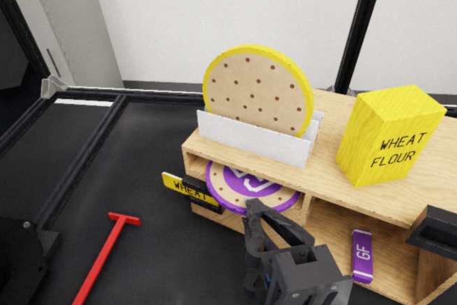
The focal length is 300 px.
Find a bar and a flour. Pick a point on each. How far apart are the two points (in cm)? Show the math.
Bar: pixel (365, 251), depth ≈ 34.5 cm
Flour: pixel (381, 131), depth ≈ 22.7 cm
Difference in the image plane ≈ 13.7 cm
Depth difference = 34.5 - 22.7 = 11.8 cm
Straight-line distance = √(difference in the image plane² + depth difference²) = √(13.7² + 11.8²) = 18.1 cm
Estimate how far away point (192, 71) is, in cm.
182.6
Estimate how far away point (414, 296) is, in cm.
32.0
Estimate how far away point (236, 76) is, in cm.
27.3
